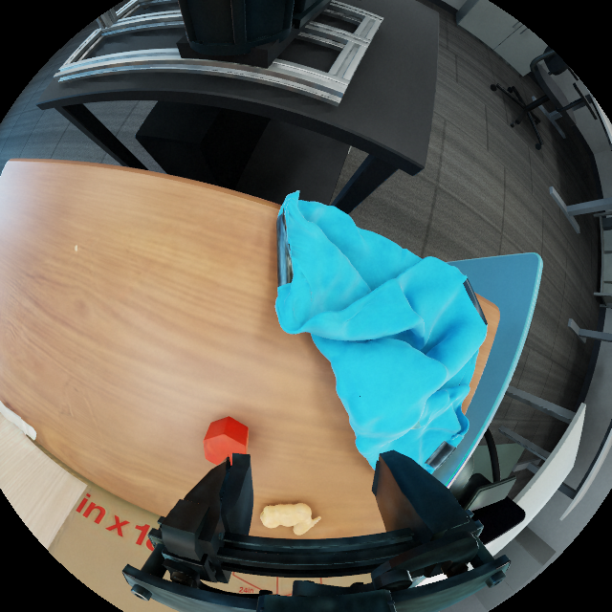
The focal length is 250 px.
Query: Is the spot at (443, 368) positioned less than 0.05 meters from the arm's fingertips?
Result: No
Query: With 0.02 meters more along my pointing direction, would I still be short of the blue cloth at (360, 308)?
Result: Yes
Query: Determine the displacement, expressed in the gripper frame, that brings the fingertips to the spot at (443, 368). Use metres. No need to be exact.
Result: right: 0.08 / up: 0.03 / forward: 0.05
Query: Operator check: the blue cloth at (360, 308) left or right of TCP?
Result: right
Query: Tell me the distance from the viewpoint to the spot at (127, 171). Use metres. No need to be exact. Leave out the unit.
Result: 0.14
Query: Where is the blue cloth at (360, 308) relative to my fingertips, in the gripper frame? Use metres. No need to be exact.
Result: right: 0.03 / up: 0.07 / forward: 0.06
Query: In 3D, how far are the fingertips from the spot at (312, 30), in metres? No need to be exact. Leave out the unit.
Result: 0.35
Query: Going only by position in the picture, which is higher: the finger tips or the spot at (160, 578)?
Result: The finger tips
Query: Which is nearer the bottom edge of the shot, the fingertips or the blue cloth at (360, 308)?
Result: The fingertips
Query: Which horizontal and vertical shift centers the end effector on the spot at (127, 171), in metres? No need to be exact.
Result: left: 0.15 / up: 0.19
